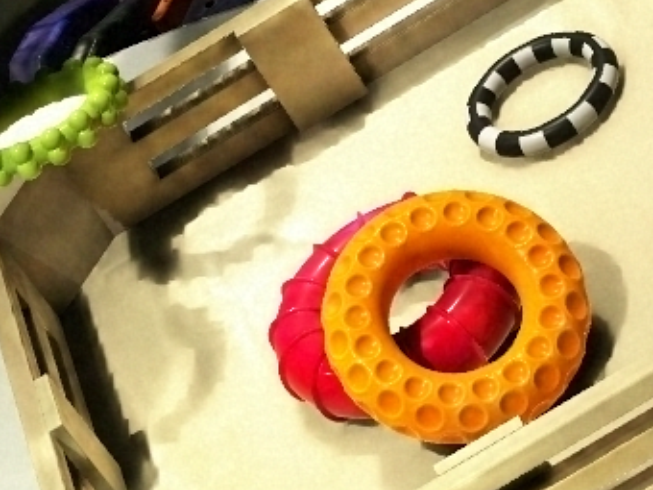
<question>Find the distance between point 37,58 and the camera. [meters] No need to be exact.</question>
<answer>1.5 meters</answer>
<question>Could you estimate how far the orange ring seen at 404,389 is from the camera in meters? No need to be exact.</question>
<answer>1.1 meters</answer>
<question>Please report the distance between the lens and the yellow-green ring seen at 75,77. [meters] No need to be exact.</question>
<answer>1.2 meters</answer>
<question>Say the depth of point 62,233. [meters] No need to be exact.</question>
<answer>1.2 meters</answer>
<question>How far is the orange ring seen at 404,389 located from the yellow-green ring seen at 75,77 in meters? No need to be exact.</question>
<answer>0.2 meters</answer>
<question>What's farther from the viewpoint: point 290,62 or point 573,329?</question>
<answer>point 290,62</answer>
<question>distance camera point 83,369
[meters] No need to be exact.</question>
<answer>1.2 meters</answer>
<question>Could you estimate how far point 77,435 is from the camera in meters? No need to be exact.</question>
<answer>1.1 meters</answer>
